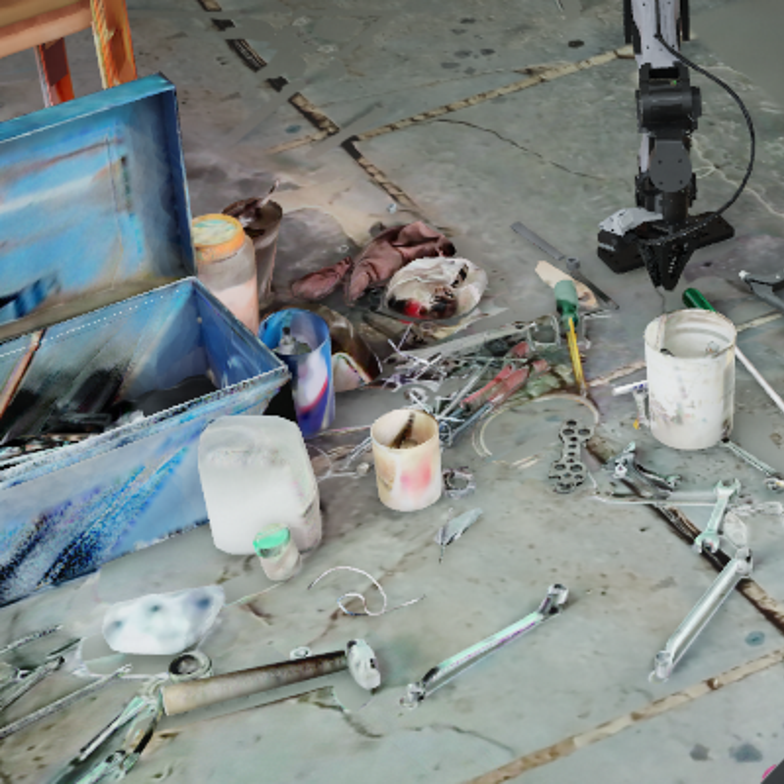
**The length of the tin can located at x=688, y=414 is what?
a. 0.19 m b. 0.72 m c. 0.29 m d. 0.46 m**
a.

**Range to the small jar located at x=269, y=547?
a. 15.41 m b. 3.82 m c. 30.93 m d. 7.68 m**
b.

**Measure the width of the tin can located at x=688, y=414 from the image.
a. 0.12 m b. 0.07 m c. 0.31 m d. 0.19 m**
a.

